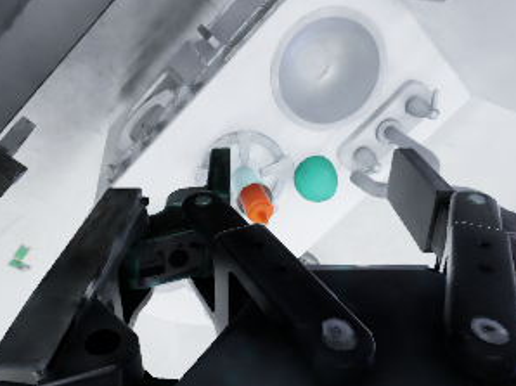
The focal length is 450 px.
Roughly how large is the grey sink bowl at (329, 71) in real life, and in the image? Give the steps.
True size ≈ 16.2 cm
Edges: (300, 126), (356, 12)
Size in pixels = √((356 - 300)² + (126 - 12)²) = 127 px
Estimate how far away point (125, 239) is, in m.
0.105
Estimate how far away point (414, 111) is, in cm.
61.1
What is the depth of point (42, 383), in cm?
6.9
